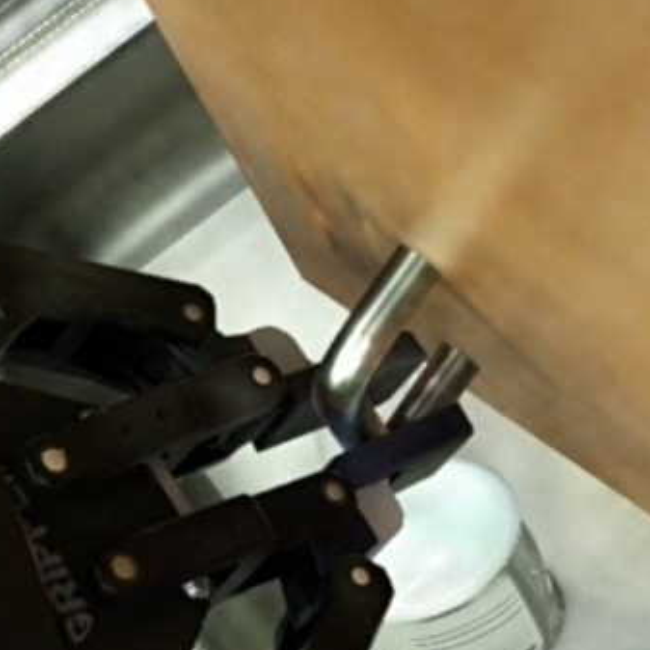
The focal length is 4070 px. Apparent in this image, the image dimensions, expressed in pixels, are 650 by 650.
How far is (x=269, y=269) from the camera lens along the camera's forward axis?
1.61 meters

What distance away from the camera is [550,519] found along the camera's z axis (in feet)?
5.18

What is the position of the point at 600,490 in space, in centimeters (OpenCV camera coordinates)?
(10.7, 6.4, 157.9)

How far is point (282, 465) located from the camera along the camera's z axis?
1590 mm

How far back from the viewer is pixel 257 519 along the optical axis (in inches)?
31.29

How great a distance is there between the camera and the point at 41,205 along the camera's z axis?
5.220 ft

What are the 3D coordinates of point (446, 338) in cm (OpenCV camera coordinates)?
(2.6, 0.3, 88.1)

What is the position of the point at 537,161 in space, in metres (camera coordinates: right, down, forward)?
(0.032, -0.025, 0.622)

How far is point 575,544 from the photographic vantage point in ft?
5.17

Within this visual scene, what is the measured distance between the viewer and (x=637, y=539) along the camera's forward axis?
1574mm

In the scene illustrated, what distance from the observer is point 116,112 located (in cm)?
156.0

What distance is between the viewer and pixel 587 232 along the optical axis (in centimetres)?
65.0
